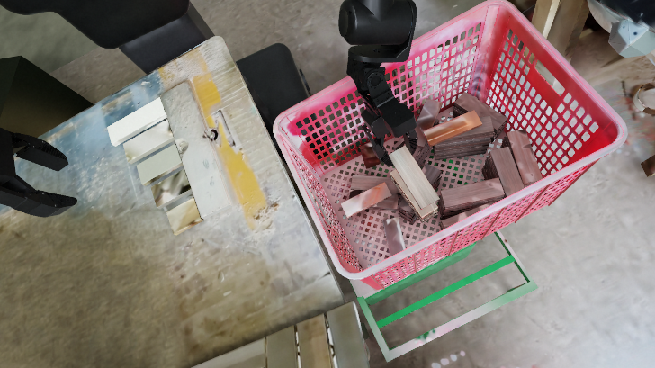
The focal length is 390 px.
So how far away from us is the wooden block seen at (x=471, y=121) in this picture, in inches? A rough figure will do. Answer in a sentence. The wooden block seen at (x=471, y=121) sits about 41 in away.
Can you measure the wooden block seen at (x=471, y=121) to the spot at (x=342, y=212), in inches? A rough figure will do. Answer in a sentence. It comes to 18 in.
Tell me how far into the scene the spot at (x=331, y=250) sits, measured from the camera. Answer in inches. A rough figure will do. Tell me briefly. Roughly 30 in from the viewpoint.
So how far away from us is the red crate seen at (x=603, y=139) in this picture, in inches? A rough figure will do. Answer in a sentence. That's 31 in.
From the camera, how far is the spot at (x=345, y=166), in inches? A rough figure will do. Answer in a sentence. I'd estimate 50 in.
